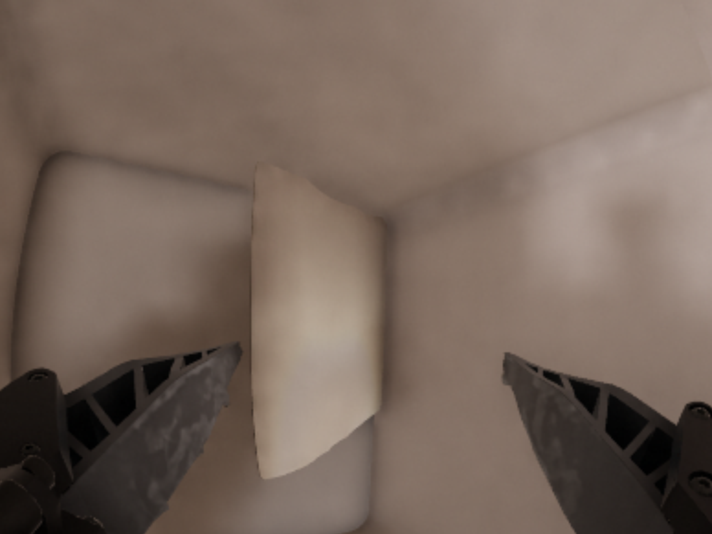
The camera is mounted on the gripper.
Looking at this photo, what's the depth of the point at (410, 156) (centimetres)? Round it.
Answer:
18 cm
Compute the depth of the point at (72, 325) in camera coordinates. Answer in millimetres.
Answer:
158 mm
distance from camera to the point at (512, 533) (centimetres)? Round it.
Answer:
16 cm
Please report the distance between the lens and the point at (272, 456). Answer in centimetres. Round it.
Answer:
12 cm
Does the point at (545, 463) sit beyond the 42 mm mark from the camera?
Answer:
yes
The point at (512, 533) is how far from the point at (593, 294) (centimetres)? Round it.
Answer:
12 cm
